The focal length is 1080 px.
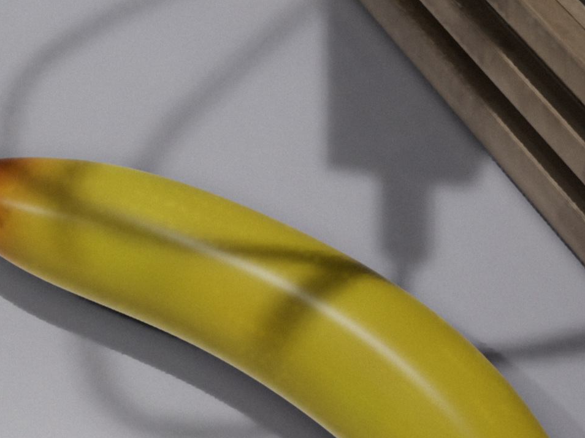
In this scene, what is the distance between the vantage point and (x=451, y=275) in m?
0.287

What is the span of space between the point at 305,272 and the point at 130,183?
1.81 inches

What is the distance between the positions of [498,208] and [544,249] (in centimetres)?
1.7

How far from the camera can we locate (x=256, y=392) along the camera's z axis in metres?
0.262

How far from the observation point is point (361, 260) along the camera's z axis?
0.939ft

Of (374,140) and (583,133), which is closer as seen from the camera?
(583,133)

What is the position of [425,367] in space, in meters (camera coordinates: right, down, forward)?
(0.028, 0.031, 0.227)

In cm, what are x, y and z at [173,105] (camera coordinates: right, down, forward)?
(-3.4, -3.2, 30.8)

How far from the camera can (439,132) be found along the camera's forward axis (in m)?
0.313

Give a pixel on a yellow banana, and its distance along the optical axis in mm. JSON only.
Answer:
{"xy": [394, 372], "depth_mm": 227}

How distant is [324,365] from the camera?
232mm

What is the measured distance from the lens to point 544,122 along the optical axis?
0.926ft

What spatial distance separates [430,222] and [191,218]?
80 millimetres

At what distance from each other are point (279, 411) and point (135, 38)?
0.125 meters

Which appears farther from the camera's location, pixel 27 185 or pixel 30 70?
pixel 30 70

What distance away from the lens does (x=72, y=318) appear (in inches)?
10.50

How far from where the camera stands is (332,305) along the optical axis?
234mm

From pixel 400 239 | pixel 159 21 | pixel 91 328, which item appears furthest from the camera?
pixel 159 21
